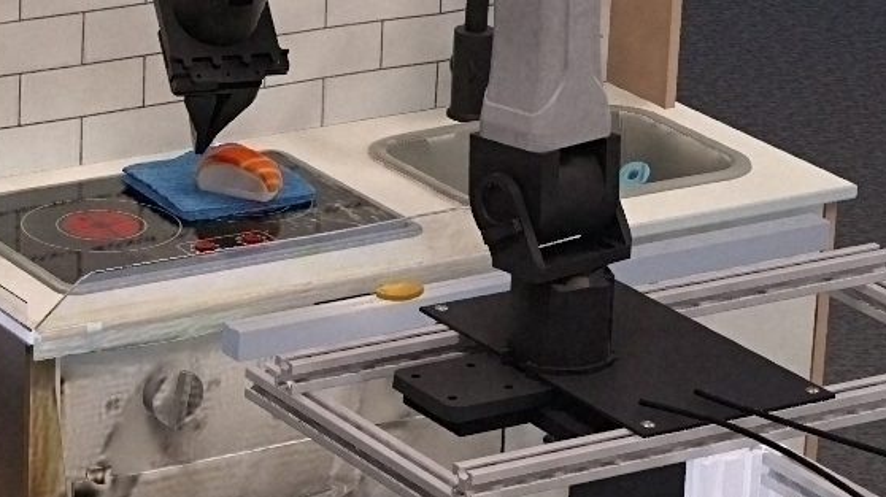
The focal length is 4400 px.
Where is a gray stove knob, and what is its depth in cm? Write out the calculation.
Location: (169, 407)
Edges: (149, 376), (196, 412)
Span in the image = sqrt((196 - 149)**2 + (412 - 376)**2) = 59 px
Physical span ~ 4.0 cm
Depth = focal length * physical span / span in the image = 4400 * 4.0 / 59 = 298.3 cm
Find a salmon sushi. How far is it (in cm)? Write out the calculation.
Location: (242, 169)
Edges: (198, 163), (282, 180)
Span in the image = sqrt((282 - 198)**2 + (180 - 163)**2) = 86 px
Physical span ~ 5.8 cm
Depth = focal length * physical span / span in the image = 4400 * 5.8 / 86 = 296.7 cm
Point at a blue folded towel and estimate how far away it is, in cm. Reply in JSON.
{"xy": [175, 189], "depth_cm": 299.6}
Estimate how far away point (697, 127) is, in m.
3.21
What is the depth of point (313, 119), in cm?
317.7
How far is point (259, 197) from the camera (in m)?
2.98
